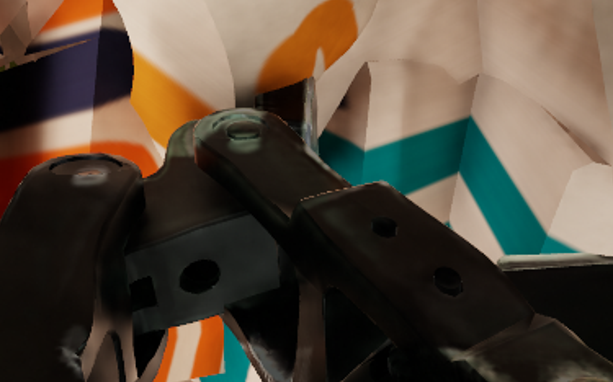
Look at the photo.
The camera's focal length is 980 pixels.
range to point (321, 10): 12.9 cm.
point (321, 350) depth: 10.4 cm.
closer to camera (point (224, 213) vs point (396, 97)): Point (224, 213).
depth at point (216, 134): 12.0 cm.
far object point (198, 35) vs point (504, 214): Point (504, 214).
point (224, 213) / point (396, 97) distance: 5.0 cm.
